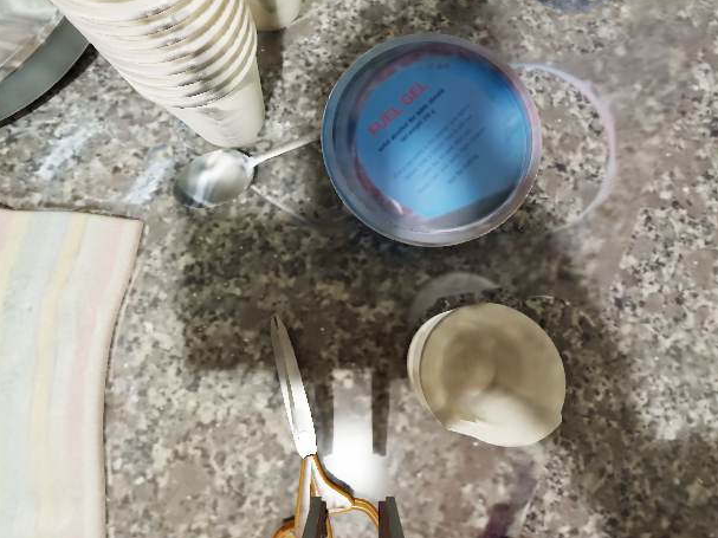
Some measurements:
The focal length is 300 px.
To line the gripper up with the metal spoon, it should move 0.067 m to the left and 0.154 m up.
Your fingertips get to the surface at column 657, row 117 if you move the hand 0.176 m to the right, 0.191 m up and 0.047 m forward.
The move that takes the tool tip to the paper cup seen at column 510, row 402, in its own frame, is 0.072 m to the right, 0.039 m up and 0.020 m forward.
From the current fingertip position, the surface at column 641, row 331 is reached by moving 0.156 m to the right, 0.069 m up and 0.043 m forward.
You point straight at the surface at column 427, row 276 after moving 0.040 m to the right and 0.099 m up.
Looking through the camera, the orange handled scissors seen at column 336, row 503 is about 0.147 m away.
To line the gripper up with the orange handled scissors seen at column 336, row 503, it needs to move 0.009 m to the left.
